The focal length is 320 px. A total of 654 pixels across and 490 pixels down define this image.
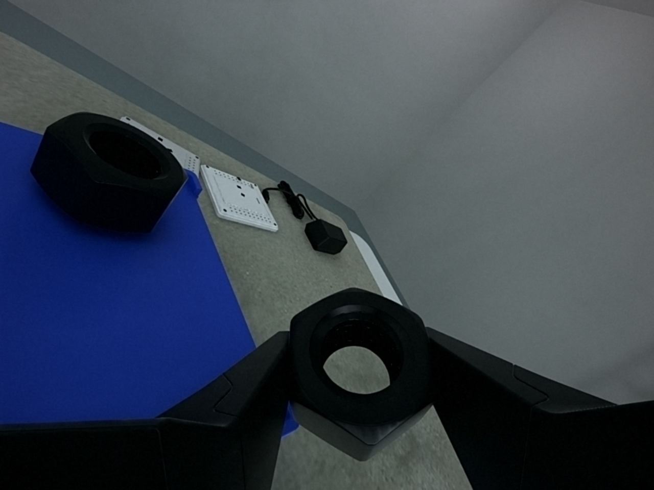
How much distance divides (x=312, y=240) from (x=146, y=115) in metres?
0.252

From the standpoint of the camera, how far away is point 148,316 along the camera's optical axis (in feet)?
0.462

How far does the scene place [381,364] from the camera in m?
0.361

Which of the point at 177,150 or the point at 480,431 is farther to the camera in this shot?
the point at 177,150

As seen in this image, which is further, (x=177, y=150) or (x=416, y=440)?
(x=177, y=150)

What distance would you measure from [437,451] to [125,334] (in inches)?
12.73

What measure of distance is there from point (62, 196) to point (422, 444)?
0.350 metres

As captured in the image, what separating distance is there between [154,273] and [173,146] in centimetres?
24.5

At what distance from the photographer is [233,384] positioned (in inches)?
2.63

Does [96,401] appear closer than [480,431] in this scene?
No

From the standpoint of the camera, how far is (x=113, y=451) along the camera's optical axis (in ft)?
0.109

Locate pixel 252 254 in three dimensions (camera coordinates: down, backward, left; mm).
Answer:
(10, -332, 78)

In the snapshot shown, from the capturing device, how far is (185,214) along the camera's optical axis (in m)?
0.206

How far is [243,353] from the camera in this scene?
163 millimetres

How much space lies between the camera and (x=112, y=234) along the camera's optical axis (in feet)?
0.515

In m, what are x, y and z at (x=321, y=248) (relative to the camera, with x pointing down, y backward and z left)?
(0.005, -0.439, 0.008)

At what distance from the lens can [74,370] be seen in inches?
4.30
